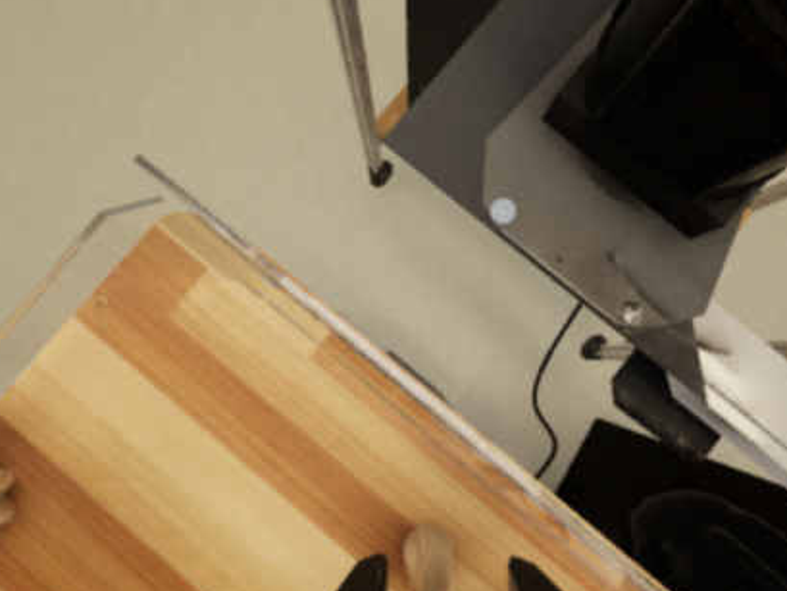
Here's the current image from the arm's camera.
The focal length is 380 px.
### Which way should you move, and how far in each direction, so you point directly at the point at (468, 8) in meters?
0.030 metres right and 0.362 metres up

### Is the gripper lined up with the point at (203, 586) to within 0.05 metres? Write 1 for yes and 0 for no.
0

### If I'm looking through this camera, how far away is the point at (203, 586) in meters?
0.183 metres

